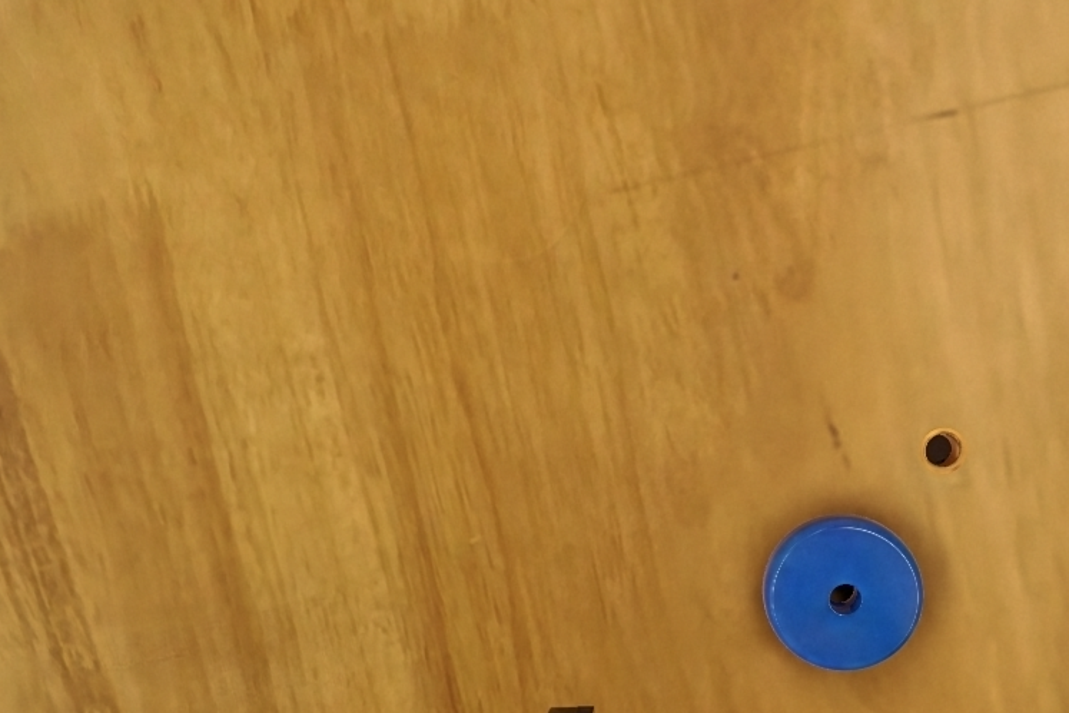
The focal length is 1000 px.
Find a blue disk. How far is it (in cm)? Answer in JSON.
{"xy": [890, 571], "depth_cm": 23.8}
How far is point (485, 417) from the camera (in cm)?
25.1
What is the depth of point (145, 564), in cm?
26.0
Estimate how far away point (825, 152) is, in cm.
23.9
